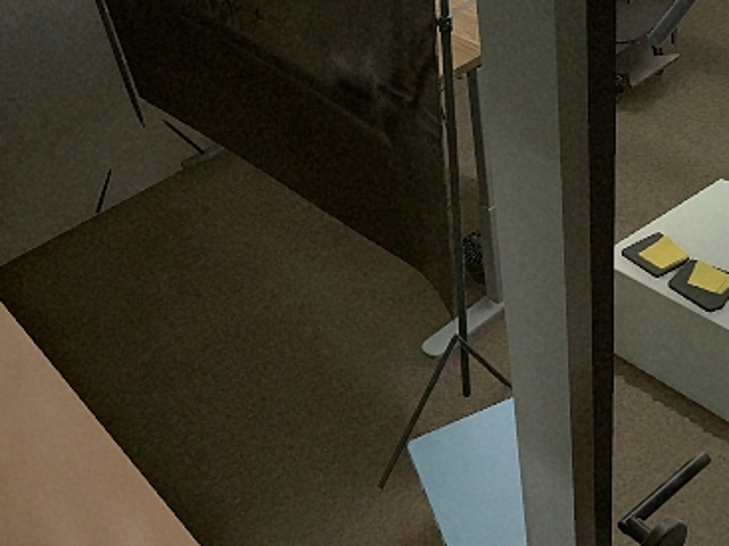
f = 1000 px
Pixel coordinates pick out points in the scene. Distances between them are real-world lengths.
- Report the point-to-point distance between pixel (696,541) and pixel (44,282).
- 7.3 feet.
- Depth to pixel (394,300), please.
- 10.1 feet.
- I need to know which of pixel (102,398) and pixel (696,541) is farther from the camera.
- Pixel (102,398).
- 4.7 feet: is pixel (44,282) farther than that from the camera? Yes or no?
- Yes.
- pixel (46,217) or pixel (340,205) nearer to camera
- Pixel (340,205).
